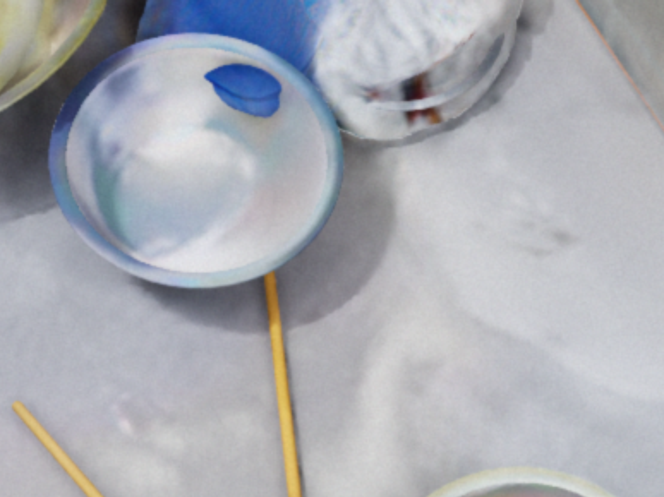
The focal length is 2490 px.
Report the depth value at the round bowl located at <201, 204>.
~1.49 m
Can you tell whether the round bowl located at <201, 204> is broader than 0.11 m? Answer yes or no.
Yes
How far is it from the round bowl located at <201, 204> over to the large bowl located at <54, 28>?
~0.14 m
